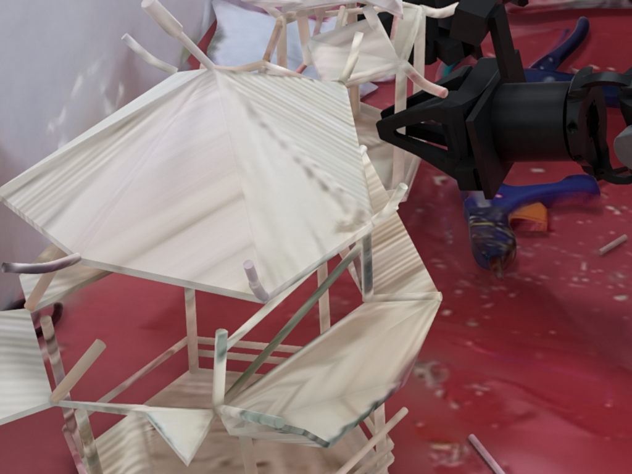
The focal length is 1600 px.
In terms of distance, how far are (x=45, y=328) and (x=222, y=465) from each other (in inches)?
6.09

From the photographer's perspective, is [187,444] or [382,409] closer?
[187,444]

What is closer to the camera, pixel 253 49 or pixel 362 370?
pixel 362 370

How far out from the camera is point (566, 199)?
1283 millimetres

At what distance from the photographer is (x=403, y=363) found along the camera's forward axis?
93.8 centimetres

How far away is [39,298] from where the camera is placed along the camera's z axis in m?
0.995

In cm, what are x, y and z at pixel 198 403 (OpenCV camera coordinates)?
(-8.2, 11.6, 111.4)

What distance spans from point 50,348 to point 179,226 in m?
0.197

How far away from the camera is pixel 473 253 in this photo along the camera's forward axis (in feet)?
4.063

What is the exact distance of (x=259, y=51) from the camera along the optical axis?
148.7 cm

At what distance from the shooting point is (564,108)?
1108 millimetres

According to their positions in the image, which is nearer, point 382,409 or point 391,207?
point 391,207

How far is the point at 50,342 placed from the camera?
1.013 m

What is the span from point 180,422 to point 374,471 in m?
0.185

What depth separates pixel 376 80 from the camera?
145.5 centimetres

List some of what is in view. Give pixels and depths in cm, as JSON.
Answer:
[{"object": "large beige stick pavilion", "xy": [301, 196], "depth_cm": 88.9}, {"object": "blue glue gun", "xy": [585, 192], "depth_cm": 127.8}, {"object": "thin rod", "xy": [485, 452], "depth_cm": 106.7}]

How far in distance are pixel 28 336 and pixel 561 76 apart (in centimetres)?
61.5

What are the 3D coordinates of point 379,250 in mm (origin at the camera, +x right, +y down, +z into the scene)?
(40, 8, 990)
